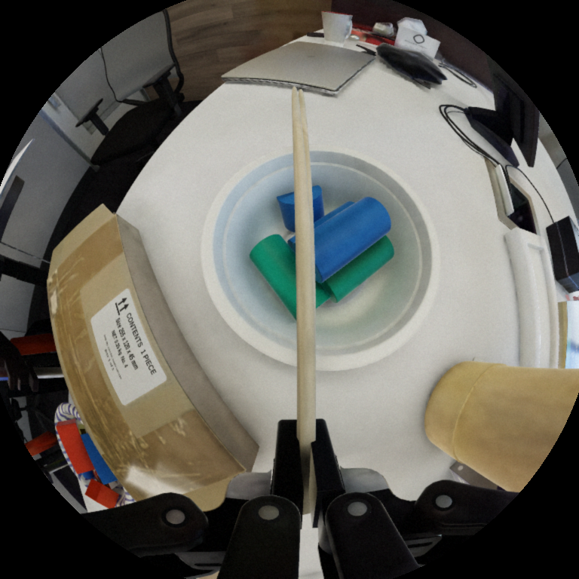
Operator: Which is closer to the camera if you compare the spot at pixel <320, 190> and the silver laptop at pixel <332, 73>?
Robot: The spot at pixel <320, 190>
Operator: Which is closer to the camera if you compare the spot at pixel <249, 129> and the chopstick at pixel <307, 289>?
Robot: The chopstick at pixel <307, 289>
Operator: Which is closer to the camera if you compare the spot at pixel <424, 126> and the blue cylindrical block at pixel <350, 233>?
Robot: The blue cylindrical block at pixel <350, 233>
